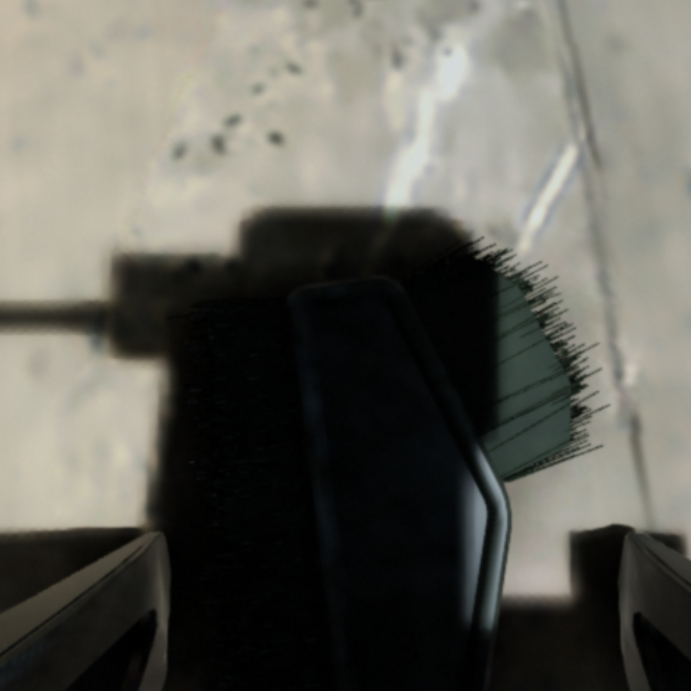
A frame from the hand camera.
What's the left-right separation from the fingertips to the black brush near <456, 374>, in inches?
0.4 inches right
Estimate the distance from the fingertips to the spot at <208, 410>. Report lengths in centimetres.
4.1 centimetres
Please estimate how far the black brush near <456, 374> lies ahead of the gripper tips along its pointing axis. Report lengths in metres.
0.009 metres
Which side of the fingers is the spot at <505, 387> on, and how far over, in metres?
0.019 metres right
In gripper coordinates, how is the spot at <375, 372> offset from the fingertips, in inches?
0.1 inches left, 1.3 inches up, 0.3 inches forward
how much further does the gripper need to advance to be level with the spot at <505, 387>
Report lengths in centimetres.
0.7 centimetres
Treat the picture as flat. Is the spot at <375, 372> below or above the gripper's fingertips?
above
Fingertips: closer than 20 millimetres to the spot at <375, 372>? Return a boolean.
false
